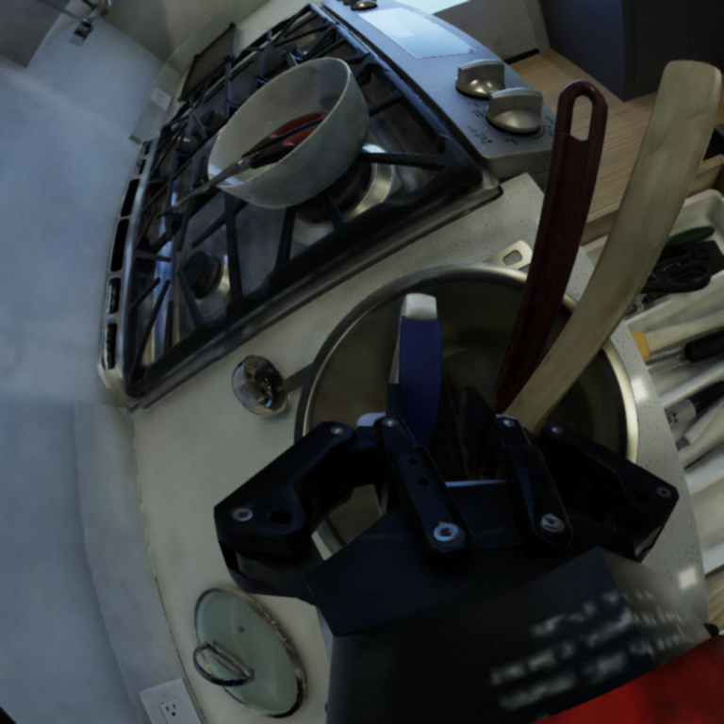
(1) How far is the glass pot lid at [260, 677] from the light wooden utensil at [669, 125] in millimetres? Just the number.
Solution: 500
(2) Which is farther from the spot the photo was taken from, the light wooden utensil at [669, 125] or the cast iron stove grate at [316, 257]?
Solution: cast iron stove grate
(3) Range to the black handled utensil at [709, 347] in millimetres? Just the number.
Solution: 255
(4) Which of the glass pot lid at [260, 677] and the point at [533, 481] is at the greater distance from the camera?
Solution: glass pot lid at [260, 677]
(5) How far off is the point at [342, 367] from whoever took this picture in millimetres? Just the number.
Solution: 208
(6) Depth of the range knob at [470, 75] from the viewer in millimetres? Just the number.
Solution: 264
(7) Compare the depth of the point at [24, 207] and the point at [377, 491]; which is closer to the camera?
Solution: point at [377, 491]
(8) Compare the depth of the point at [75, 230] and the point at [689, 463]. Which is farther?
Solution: point at [75, 230]
